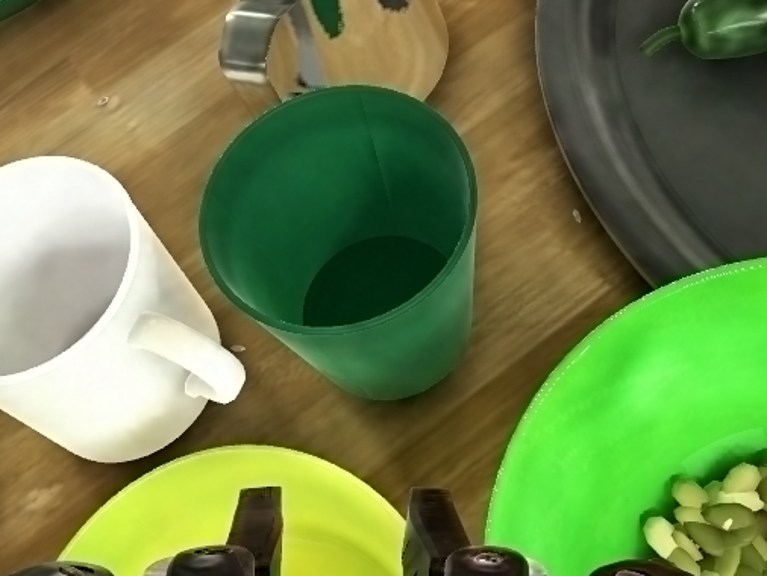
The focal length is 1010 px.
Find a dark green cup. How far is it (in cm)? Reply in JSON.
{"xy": [346, 199], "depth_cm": 32.5}
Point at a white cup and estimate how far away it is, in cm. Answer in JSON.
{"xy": [44, 264], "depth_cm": 33.6}
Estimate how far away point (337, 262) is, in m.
0.341
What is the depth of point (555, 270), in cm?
33.6
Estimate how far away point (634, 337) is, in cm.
25.4
